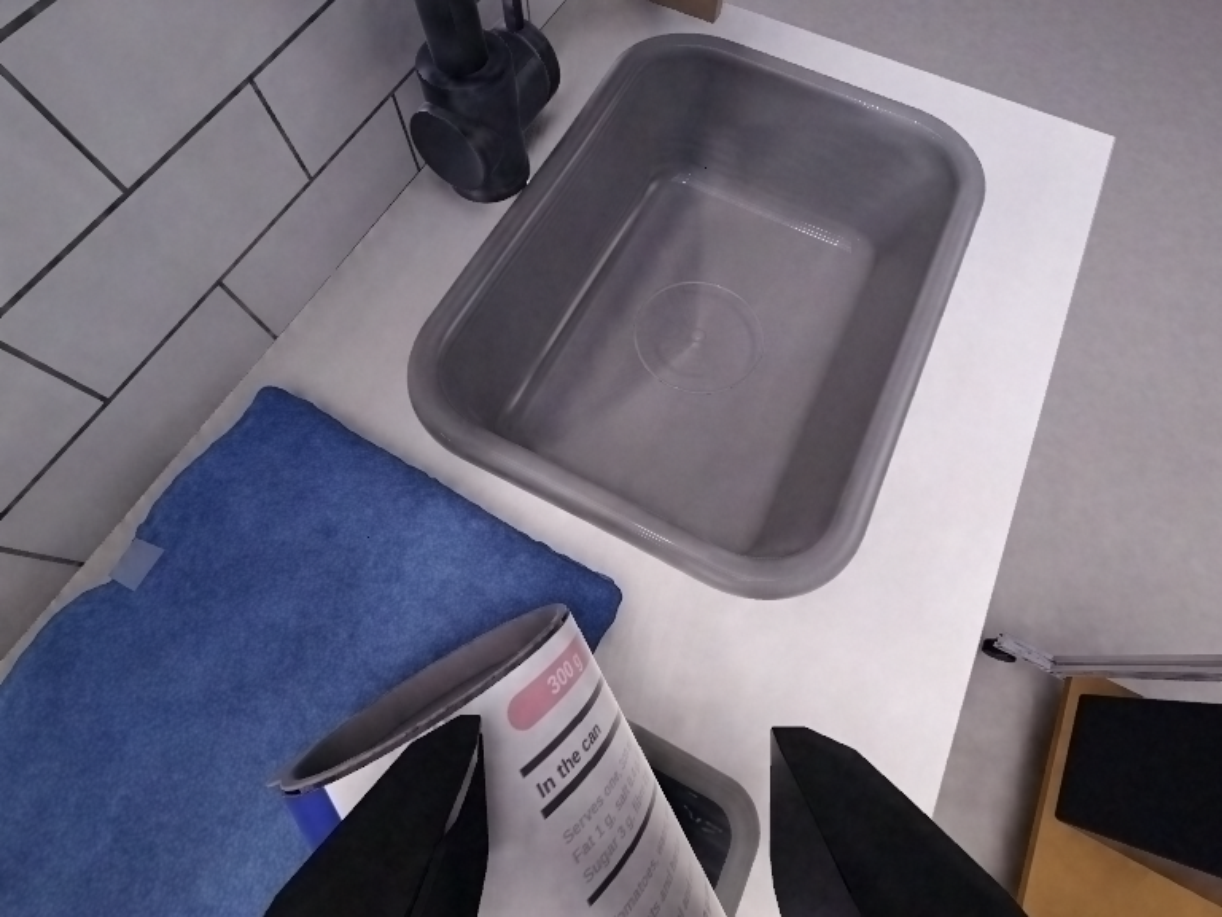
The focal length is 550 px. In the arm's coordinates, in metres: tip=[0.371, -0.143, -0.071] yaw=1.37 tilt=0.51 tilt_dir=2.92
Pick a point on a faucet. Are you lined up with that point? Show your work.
Faucet: pixel (444, 32)
Where the gripper would land: (624, 756)
Offset right in the picture ≈ -0.057 m
Offset up in the picture ≈ 0.212 m
Picture right, in the arm's axes = (cos(yaw), sin(yaw)) = (cos(1.37), sin(1.37)) = (0.199, 0.980)
Picture up, in the arm's axes = (-sin(yaw), cos(yaw)) = (-0.980, 0.199)
Move = offset right * picture right + offset up * picture up = -0.057 * (0.199, 0.980) + 0.212 * (-0.980, 0.199) = (-0.219, -0.014) m
Target = tip + move = (0.371, -0.143) + (-0.219, -0.014) = (0.152, -0.157) m
Length of the move = sqrt((-0.219)^2 + (-0.014)^2) = 0.219 m
Lined up (within 0.02 m)? 0.219 >= 0.02, so no
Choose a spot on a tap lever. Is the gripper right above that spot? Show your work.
Tap lever: pixel (514, 16)
Where the gripper would land: (624, 756)
Offset right in the picture ≈ -0.040 m
Offset up in the picture ≈ 0.251 m
Picture right, in the arm's axes = (cos(yaw), sin(yaw)) = (cos(1.37), sin(1.37)) = (0.199, 0.980)
Picture up, in the arm's axes = (-sin(yaw), cos(yaw)) = (-0.980, 0.199)
Move = offset right * picture right + offset up * picture up = -0.040 * (0.199, 0.980) + 0.251 * (-0.980, 0.199) = (-0.254, 0.011) m
Target = tip + move = (0.371, -0.143) + (-0.254, 0.011) = (0.117, -0.132) m
Length of the move = sqrt((-0.254)^2 + 0.011^2) = 0.254 m
Lined up (within 0.02 m)? 0.254 >= 0.02, so no
